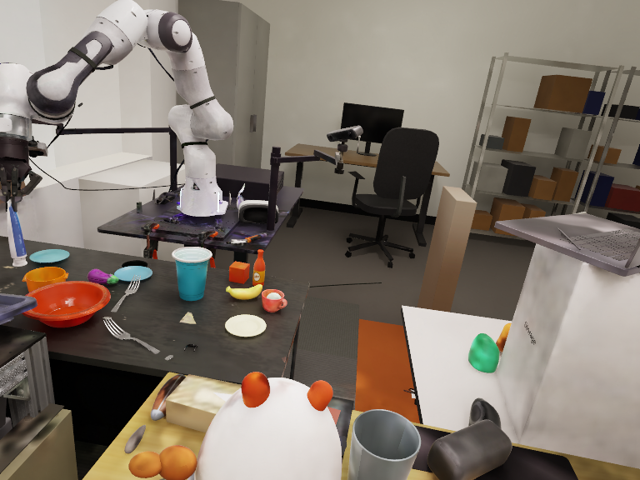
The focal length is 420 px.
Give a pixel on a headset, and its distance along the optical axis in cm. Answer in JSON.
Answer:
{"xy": [251, 207], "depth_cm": 165.7}

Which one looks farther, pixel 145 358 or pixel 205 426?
pixel 145 358

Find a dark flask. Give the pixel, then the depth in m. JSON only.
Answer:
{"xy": [494, 445], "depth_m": 0.639}

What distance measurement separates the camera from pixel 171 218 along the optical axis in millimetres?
1590

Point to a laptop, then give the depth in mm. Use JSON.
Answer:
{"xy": [599, 251], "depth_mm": 770}

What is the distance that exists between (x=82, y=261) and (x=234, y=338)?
60.7 cm

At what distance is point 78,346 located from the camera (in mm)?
876

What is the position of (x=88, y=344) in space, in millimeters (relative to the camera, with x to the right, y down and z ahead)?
(-487, 220, 885)

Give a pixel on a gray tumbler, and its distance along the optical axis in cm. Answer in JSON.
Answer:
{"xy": [374, 442], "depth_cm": 59.6}

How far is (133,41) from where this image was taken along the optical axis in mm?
1163

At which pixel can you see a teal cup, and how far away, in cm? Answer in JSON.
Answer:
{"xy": [193, 291], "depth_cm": 108.9}

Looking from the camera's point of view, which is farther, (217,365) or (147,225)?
(147,225)

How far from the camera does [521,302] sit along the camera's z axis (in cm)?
101.8

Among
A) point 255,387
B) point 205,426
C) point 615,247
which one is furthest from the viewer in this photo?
point 615,247

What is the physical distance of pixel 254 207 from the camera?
166.4 cm

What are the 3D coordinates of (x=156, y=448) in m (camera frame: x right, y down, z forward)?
(-0.246, 0.314, 0.632)

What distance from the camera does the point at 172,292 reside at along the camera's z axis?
1.131 m

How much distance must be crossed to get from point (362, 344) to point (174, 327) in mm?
1524

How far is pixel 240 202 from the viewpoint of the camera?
171.6 cm

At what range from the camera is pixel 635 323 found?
0.755 metres

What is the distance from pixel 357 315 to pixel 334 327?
0.226m

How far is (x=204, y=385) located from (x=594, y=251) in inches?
28.90
